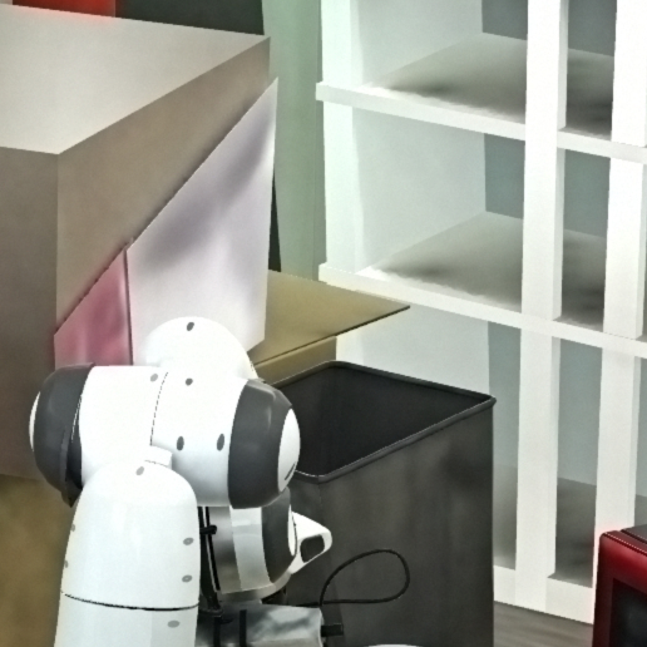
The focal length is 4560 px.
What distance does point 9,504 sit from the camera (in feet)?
14.303

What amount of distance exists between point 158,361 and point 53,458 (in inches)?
5.59

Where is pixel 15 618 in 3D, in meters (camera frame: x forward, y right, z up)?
(4.406, -0.298, -0.285)

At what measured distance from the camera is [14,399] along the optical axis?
4261 millimetres

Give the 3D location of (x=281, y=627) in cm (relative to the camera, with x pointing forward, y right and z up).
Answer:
(412.2, -3.8, -27.5)

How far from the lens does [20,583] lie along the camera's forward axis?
440.1cm

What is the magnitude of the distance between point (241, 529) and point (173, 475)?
427 mm

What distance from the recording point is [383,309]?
15.920ft

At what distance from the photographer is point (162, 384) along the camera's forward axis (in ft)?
12.042

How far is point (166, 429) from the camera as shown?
3.647 m

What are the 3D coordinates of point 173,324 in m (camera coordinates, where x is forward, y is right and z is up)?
(3.773, -0.124, -0.001)

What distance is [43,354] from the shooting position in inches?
166.69

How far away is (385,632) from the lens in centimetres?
449.2

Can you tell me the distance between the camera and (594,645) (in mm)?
4342

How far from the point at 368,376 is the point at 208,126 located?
36.9 centimetres
